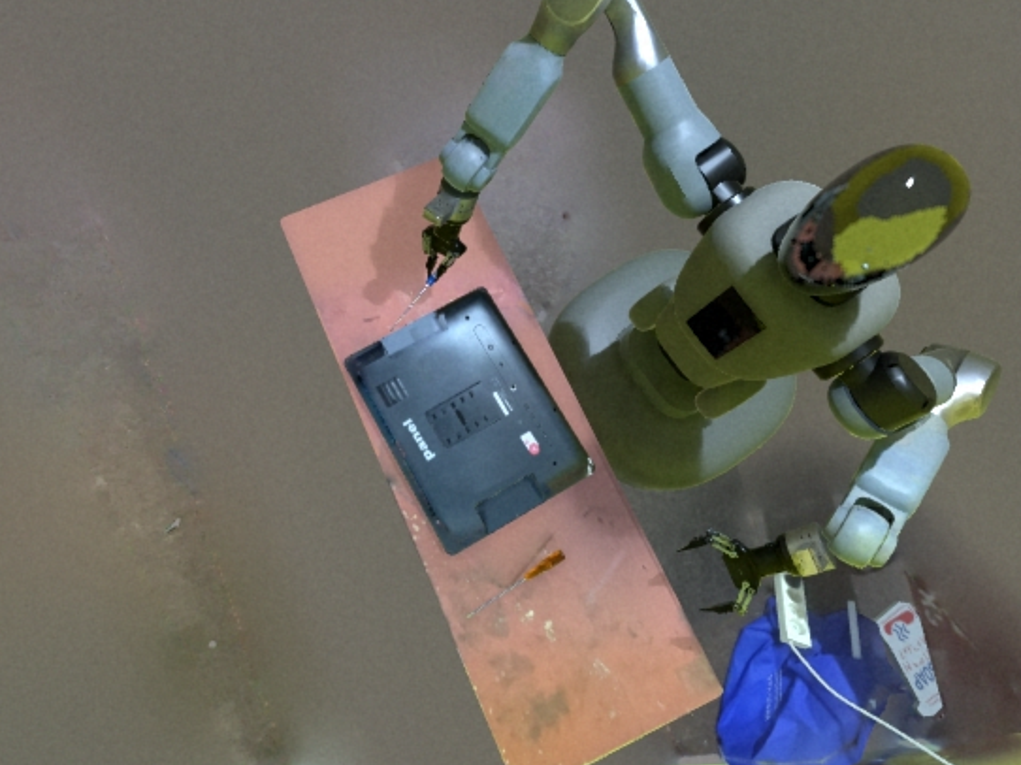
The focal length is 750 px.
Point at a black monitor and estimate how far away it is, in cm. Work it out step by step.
Location: (488, 453)
Edges: (415, 320), (523, 514)
Size in the image = √((523 − 415)² + (514 − 320)²) = 222 px
True size ≈ 45.8 cm
Distance from the camera = focal length × true size ÷ size in the image = 750 × 45.8 ÷ 222 = 154.7 cm
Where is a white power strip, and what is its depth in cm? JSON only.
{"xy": [794, 594], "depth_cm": 187.1}
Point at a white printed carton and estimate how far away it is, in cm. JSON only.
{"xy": [905, 635], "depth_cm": 188.3}
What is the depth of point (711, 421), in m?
1.78
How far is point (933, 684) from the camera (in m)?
1.85
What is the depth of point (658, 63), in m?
1.11
